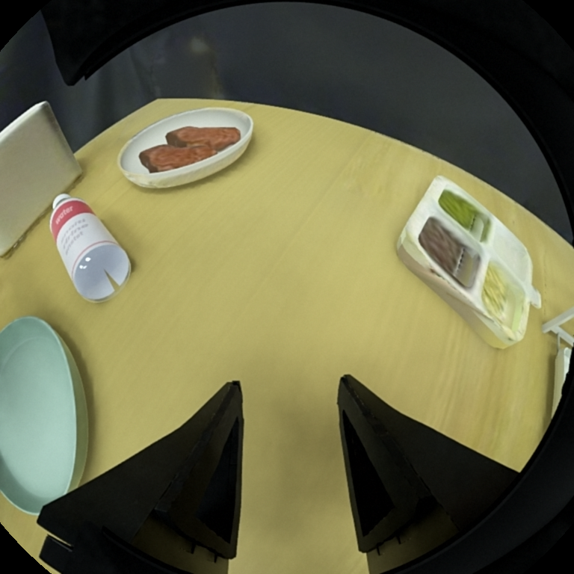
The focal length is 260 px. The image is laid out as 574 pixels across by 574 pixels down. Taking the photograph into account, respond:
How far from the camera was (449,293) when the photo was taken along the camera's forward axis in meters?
0.20

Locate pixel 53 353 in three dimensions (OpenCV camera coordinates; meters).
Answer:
(-0.237, 0.067, 0.177)

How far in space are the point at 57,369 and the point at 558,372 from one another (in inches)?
20.31

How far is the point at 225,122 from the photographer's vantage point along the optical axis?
0.36 metres

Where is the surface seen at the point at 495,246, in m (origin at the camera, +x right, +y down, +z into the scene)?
(0.251, -0.049, 0.234)

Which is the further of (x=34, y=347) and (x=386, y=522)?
(x=34, y=347)

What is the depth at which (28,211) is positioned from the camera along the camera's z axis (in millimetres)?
250

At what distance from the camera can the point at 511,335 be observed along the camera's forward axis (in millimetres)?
167

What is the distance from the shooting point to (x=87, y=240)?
177 mm

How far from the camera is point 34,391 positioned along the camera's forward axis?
0.15 meters

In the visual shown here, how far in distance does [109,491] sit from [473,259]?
12.07 inches

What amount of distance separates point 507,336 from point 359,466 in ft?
0.67

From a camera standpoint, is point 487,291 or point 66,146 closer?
point 487,291

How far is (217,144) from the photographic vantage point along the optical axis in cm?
30.9

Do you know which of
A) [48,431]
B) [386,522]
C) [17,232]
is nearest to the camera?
[386,522]

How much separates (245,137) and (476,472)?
1.165ft

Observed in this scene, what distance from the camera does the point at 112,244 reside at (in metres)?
0.19
